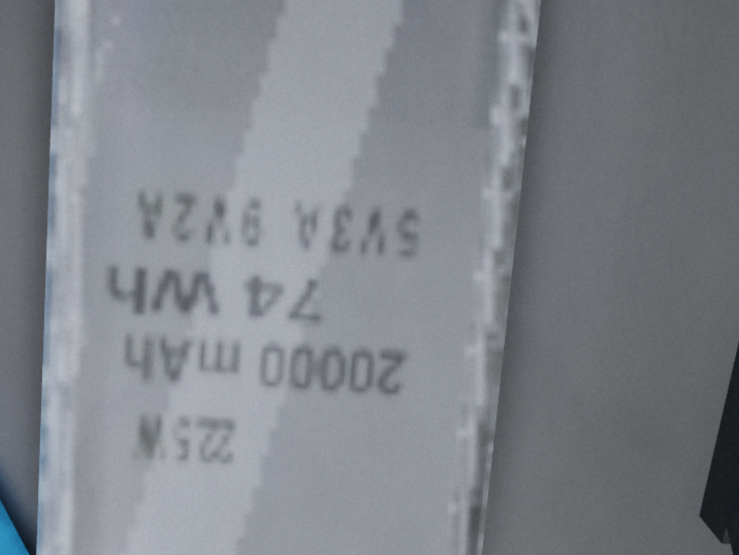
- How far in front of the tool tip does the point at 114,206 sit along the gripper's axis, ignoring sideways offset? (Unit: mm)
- 42 mm
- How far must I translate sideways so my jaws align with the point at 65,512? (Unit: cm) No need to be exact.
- left 3 cm
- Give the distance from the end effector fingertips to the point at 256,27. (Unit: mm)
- 57 mm
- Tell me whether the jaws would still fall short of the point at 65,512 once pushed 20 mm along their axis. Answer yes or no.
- yes
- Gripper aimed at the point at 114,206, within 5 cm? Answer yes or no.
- yes
